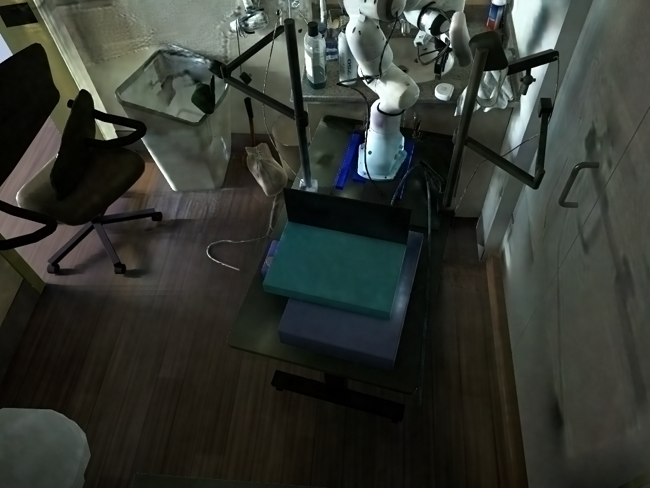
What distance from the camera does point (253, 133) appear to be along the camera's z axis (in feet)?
10.065

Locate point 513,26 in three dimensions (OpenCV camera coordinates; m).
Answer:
(0.804, -0.925, 2.295)

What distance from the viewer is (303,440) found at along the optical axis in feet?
7.489

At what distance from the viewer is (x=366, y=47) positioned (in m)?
1.600

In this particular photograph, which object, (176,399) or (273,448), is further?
(176,399)

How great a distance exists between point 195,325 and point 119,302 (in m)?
0.425

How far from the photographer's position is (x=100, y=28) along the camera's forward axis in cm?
267.8

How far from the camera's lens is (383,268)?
5.517 ft

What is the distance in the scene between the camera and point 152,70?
2707mm

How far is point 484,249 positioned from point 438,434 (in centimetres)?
92.5

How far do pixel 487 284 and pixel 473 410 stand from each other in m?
0.648

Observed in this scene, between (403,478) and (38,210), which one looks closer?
(403,478)

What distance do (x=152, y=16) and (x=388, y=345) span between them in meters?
2.002

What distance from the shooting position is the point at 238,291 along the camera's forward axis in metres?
2.722

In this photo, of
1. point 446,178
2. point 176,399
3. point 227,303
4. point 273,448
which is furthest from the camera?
point 227,303

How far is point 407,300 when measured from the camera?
1667 mm

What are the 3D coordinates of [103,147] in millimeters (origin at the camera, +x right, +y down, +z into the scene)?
(-1028, -450, 2507)
